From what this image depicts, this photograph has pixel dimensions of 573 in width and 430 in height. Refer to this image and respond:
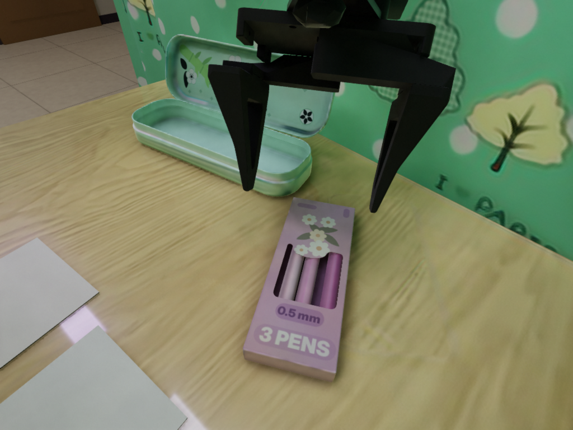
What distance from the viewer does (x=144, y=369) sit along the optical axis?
193mm

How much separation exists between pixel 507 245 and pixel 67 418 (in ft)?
1.123

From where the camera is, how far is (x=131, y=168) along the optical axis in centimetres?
33.6

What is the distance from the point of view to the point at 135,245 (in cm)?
26.1

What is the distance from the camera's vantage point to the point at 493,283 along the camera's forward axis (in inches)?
9.66

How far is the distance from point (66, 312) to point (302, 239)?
175 mm

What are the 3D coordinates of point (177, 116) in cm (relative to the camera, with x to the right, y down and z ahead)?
(-14.5, -13.0, 41.1)

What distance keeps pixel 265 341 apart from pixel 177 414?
0.201 ft

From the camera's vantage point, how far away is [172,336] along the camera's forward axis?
8.18 inches

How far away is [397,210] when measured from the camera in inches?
11.85

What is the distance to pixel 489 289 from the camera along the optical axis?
0.241 metres

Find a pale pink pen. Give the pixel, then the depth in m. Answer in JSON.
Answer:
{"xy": [296, 267], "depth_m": 0.232}

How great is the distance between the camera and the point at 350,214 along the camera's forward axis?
0.885 ft

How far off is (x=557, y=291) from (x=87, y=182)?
431mm

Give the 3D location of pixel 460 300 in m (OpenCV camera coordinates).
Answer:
(0.131, 0.064, 0.233)

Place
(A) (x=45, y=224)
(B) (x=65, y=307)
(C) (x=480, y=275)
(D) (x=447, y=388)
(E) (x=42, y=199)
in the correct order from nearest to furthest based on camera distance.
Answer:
(D) (x=447, y=388) < (B) (x=65, y=307) < (C) (x=480, y=275) < (A) (x=45, y=224) < (E) (x=42, y=199)

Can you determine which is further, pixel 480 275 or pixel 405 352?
pixel 480 275
